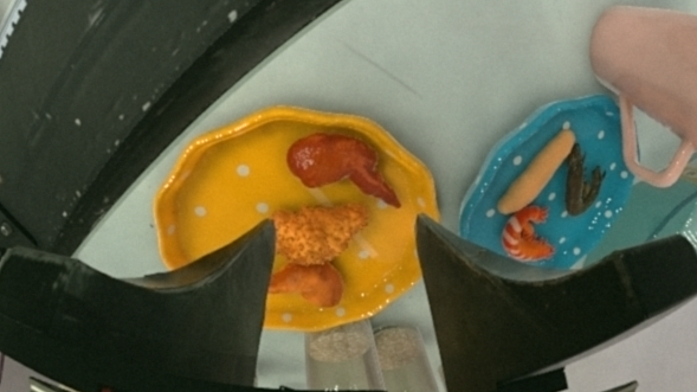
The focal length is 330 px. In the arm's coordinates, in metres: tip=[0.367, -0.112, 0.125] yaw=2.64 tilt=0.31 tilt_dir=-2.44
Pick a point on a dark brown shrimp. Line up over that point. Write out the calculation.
Dark brown shrimp: pixel (581, 205)
Spot straight below the gripper: (332, 160)
Gap right in the image ≈ 0.215 m
Gap up in the image ≈ -0.067 m
Image right, in the arm's axes = (cos(yaw), sin(yaw)) = (cos(2.64), sin(2.64)) = (-0.877, 0.481)
Image up, in the arm's axes = (-sin(yaw), cos(yaw)) = (-0.481, -0.877)
Move = gap right × image right + gap up × image up = 0.215 × (-0.877, 0.481) + (-0.067) × (-0.481, -0.877) = (-0.156, 0.162) m
Target = tip + move = (0.367, -0.112) + (-0.156, 0.162) = (0.211, 0.050) m
Length of the move = √((-0.156)² + 0.162²) = 0.225 m
Lined up before the move (within 0.02 m)? 0.225 ≥ 0.02, so no
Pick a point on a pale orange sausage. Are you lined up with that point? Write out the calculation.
Pale orange sausage: pixel (542, 162)
Spot straight below the gripper: (332, 160)
Gap right in the image ≈ 0.152 m
Gap up in the image ≈ -0.019 m
Image right, in the arm's axes = (cos(yaw), sin(yaw)) = (cos(2.64), sin(2.64)) = (-0.877, 0.481)
Image up, in the arm's axes = (-sin(yaw), cos(yaw)) = (-0.481, -0.877)
Move = gap right × image right + gap up × image up = 0.152 × (-0.877, 0.481) + (-0.019) × (-0.481, -0.877) = (-0.124, 0.090) m
Target = tip + move = (0.367, -0.112) + (-0.124, 0.090) = (0.243, -0.022) m
Length of the move = √((-0.124)² + 0.090²) = 0.153 m
Lined up (within 0.02 m)? 0.153 ≥ 0.02, so no
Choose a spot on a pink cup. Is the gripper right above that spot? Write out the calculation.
Pink cup: pixel (657, 76)
Spot straight below the gripper: (332, 160)
Gap right in the image ≈ 0.185 m
Gap up in the image ≈ 0.064 m
Image right, in the arm's axes = (cos(yaw), sin(yaw)) = (cos(2.64), sin(2.64)) = (-0.877, 0.481)
Image up, in the arm's axes = (-sin(yaw), cos(yaw)) = (-0.481, -0.877)
Move = gap right × image right + gap up × image up = 0.185 × (-0.877, 0.481) + 0.064 × (-0.481, -0.877) = (-0.193, 0.033) m
Target = tip + move = (0.367, -0.112) + (-0.193, 0.033) = (0.174, -0.079) m
Length of the move = √((-0.193)² + 0.033²) = 0.196 m
Lined up (within 0.02 m)? 0.196 ≥ 0.02, so no
